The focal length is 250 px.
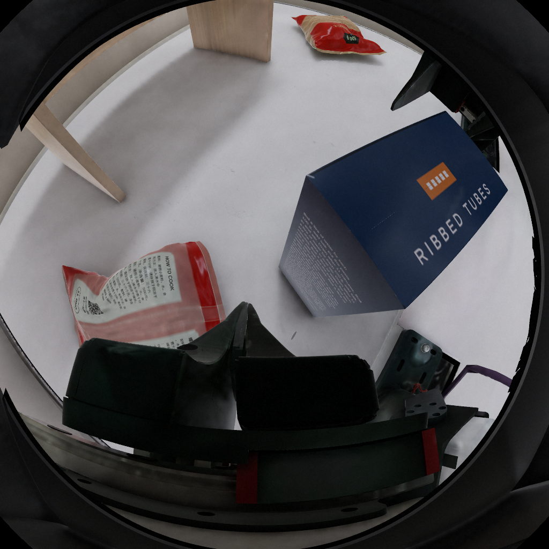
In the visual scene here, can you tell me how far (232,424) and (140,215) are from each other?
29.6 cm

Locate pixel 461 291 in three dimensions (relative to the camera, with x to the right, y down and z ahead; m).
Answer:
(0.268, 0.024, 0.292)

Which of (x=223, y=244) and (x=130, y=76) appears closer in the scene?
(x=223, y=244)

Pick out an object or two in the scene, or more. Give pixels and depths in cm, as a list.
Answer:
- blue pasta box (384, 257): 10.1 cm
- red pasta bag (349, 40): 35.3 cm

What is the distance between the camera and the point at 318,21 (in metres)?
0.341

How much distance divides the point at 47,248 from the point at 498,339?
2.410ft

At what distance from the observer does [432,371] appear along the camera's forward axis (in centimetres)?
26.0

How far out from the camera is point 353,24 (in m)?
0.362

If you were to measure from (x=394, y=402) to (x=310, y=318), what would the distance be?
0.134 meters

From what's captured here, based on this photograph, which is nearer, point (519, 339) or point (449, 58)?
point (449, 58)

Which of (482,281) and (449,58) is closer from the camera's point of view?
(449,58)

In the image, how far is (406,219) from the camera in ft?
0.344

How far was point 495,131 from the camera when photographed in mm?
158

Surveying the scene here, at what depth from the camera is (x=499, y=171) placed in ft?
1.145

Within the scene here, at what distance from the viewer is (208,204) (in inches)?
12.09

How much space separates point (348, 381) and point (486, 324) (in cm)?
40.4

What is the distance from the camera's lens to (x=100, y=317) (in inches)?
8.48

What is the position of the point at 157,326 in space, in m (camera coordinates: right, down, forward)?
(-0.107, 0.048, 0.210)
